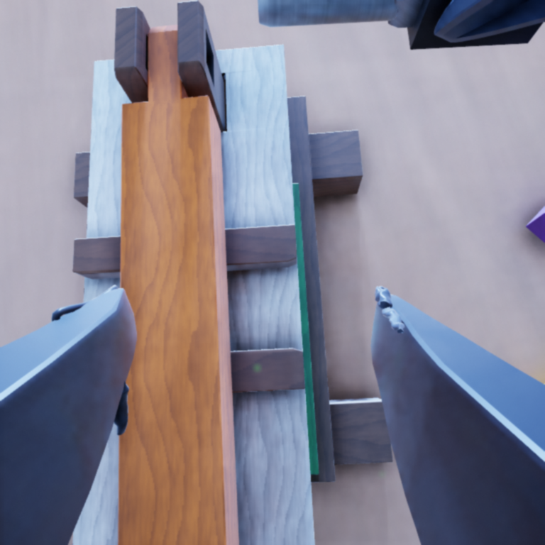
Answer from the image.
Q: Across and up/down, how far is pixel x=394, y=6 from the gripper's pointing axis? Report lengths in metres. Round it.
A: Right: 0.04 m, then up: 0.05 m
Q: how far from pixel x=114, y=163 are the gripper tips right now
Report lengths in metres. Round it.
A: Approximately 0.10 m
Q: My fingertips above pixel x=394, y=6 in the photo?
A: No
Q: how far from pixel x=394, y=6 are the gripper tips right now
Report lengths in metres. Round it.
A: Approximately 0.09 m
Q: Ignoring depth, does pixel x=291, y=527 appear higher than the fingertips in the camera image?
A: No
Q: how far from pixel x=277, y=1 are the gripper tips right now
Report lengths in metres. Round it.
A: Approximately 0.09 m
